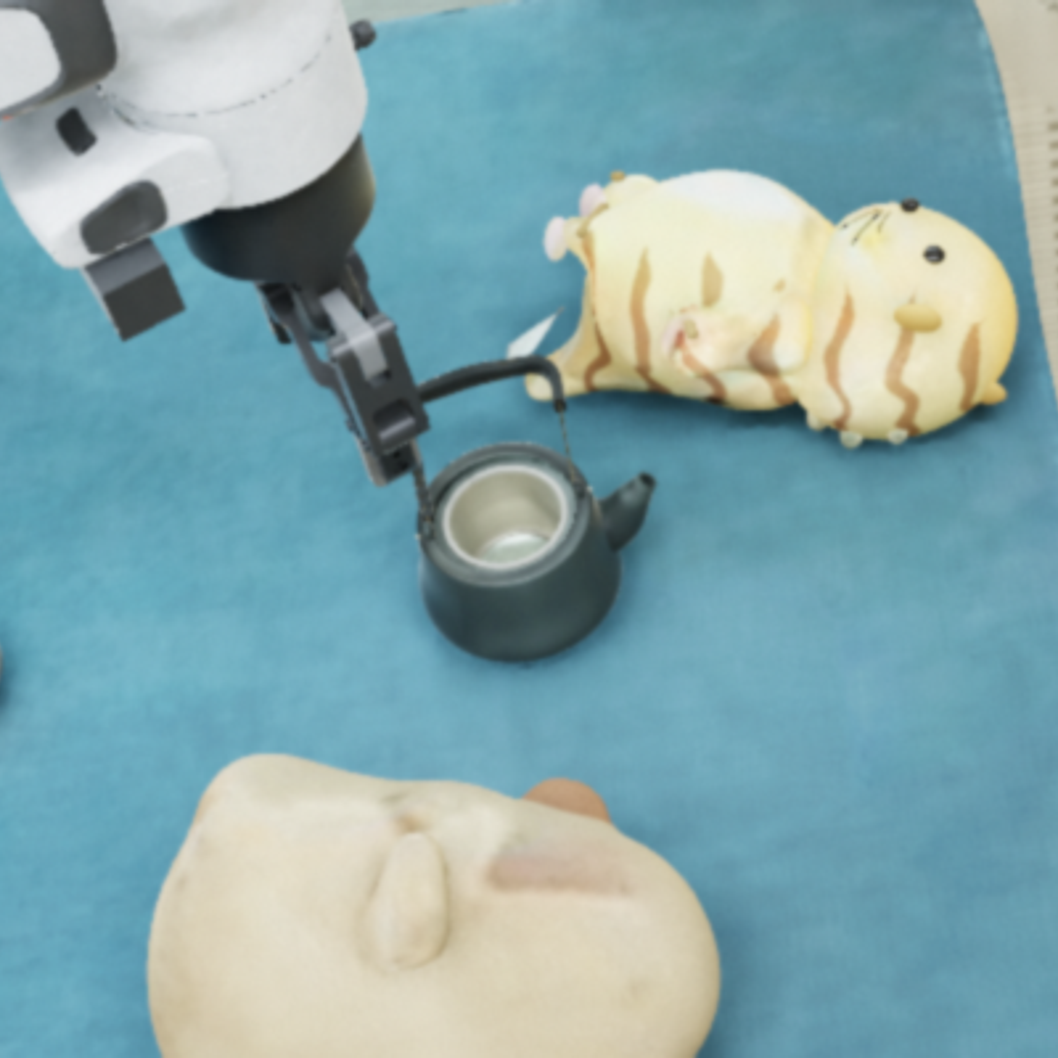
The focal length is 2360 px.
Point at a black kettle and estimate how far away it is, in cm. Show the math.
Location: (585, 577)
Edge pixels: (418, 514), (650, 502)
Size in the image = √((650 − 418)² + (514 − 502)²) = 232 px
Actual size ≈ 10.5 cm
Depth = focal length × actual size ÷ size in the image = 2360 × 10.5 ÷ 232 = 106.8 cm
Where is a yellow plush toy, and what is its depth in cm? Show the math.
Location: (763, 263)
Edge pixels: (586, 277), (1012, 344)
Size in the image = √((1012 − 586)² + (344 − 277)²) = 431 px
Actual size ≈ 19.6 cm
Depth = focal length × actual size ÷ size in the image = 2360 × 19.6 ÷ 431 = 107.3 cm
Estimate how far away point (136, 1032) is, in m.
1.01
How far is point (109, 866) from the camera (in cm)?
105.6
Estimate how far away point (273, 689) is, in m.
1.10
